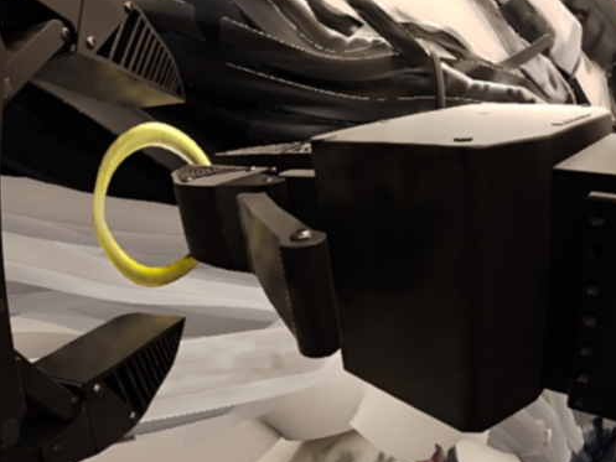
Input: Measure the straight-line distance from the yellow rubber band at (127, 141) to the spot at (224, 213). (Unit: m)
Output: 0.062m
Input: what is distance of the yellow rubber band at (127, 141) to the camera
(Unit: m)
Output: 0.168m
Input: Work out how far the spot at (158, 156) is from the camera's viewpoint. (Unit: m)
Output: 0.257m
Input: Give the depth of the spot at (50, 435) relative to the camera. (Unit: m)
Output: 0.098m
